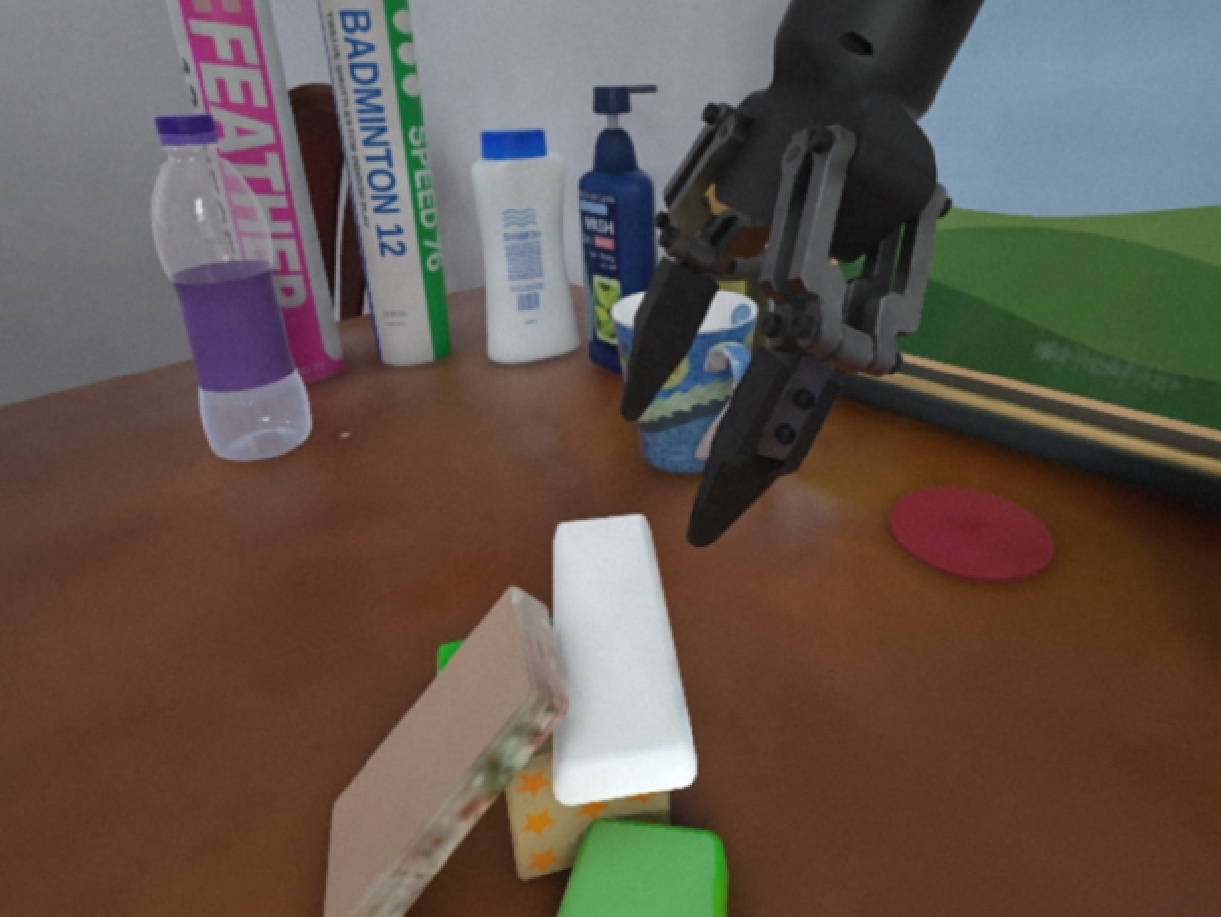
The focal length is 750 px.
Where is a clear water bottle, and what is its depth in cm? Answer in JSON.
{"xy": [263, 396], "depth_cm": 50.6}
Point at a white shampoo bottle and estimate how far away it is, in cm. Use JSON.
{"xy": [516, 244], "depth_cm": 64.2}
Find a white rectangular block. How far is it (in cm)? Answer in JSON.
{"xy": [621, 657], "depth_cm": 25.7}
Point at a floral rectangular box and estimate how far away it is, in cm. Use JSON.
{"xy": [380, 864], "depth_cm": 22.4}
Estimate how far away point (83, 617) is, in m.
0.376
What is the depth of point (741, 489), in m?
0.201
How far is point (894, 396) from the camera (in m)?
0.562
